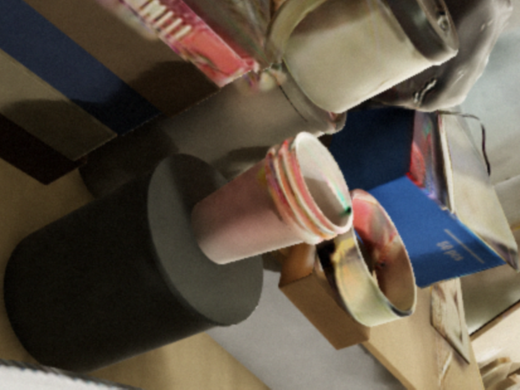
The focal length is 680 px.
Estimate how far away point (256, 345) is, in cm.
46.8
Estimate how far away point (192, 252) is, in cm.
31.0
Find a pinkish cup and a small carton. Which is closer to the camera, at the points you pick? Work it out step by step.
Pinkish cup: at (293, 172), depth ≈ 28.4 cm
Small carton: at (304, 292), depth ≈ 35.2 cm
Depths: 28.4 < 35.2
Answer: pinkish cup
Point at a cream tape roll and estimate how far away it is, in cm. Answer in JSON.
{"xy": [385, 252], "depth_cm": 40.7}
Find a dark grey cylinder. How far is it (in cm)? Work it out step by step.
Pixel: (78, 274)
Edge pixels: (94, 200), (162, 346)
Apparent size = √((162 - 94)² + (346 - 200)²) = 161 px
Physical size ≈ 7.8 cm
Depth = focal length · physical size / apparent size = 680 · 7.8 / 161 = 32.9 cm
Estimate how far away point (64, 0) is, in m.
0.29
